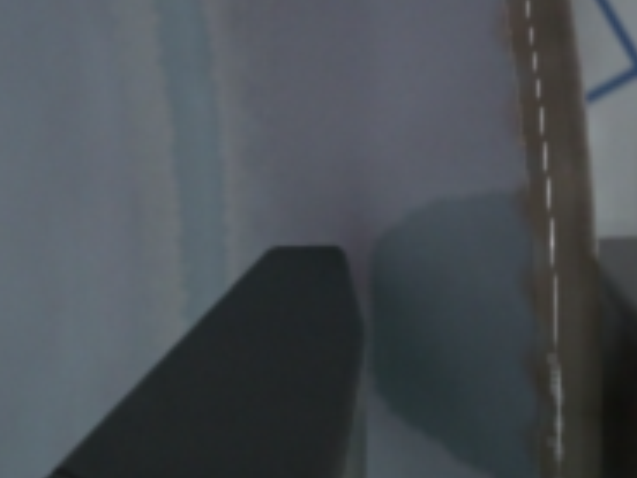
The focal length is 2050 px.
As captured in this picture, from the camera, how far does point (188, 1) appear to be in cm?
11.9

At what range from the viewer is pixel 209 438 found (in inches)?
3.06

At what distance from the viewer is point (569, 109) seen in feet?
0.30

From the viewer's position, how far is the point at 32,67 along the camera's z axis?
0.472ft

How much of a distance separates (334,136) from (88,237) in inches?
1.63

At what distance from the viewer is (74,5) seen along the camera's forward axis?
138mm

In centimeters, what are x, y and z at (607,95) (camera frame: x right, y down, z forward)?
(2.3, -1.2, 16.4)

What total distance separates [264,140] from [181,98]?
0.54 inches

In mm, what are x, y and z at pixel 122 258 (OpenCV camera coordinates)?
(-13, 1, 141)

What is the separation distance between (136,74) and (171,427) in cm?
5.7

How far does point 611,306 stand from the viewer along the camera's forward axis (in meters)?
0.10

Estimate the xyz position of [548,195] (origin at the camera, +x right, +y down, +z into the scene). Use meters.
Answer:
(0.010, -0.002, 0.092)

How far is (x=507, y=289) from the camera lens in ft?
0.32

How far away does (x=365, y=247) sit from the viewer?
10.7 cm

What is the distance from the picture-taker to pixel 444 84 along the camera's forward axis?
9.7 cm

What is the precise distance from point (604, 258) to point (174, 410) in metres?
0.03
